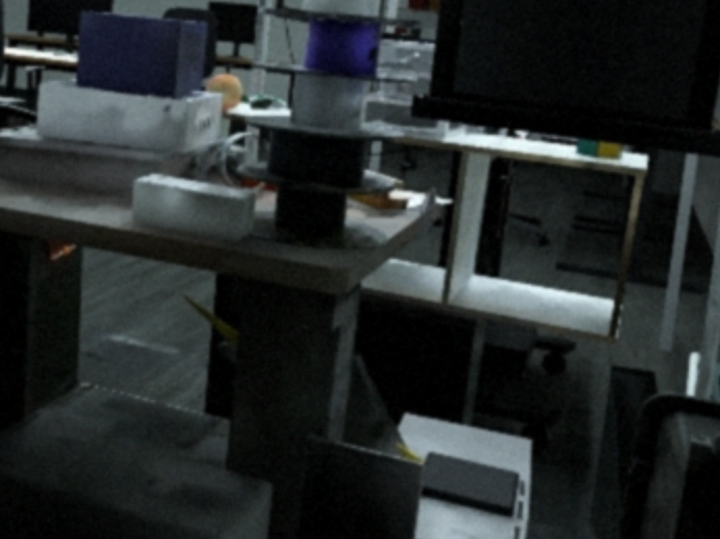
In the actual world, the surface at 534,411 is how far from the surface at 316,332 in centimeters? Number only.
147
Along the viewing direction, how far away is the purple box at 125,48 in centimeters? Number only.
136
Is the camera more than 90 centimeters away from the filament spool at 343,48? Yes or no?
Yes
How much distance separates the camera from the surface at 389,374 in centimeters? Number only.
192
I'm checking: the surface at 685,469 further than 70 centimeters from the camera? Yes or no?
Yes
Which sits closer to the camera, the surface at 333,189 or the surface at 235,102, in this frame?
surface at 333,189
